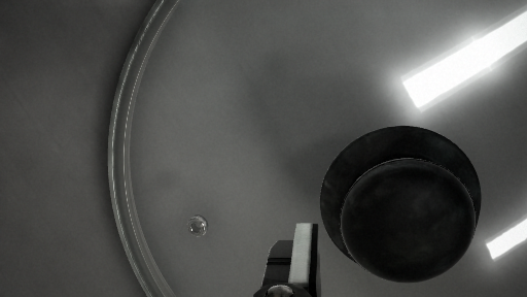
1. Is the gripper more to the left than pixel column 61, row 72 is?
nope
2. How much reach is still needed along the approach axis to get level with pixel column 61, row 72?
That'd be 74 millimeters.
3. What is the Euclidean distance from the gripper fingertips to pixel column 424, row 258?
20 millimeters, roughly.
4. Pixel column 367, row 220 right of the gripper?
nope
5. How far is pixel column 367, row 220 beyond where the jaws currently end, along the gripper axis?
About 16 millimeters, forward only.
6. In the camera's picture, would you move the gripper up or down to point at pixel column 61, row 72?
Go up to aim at pixel column 61, row 72.
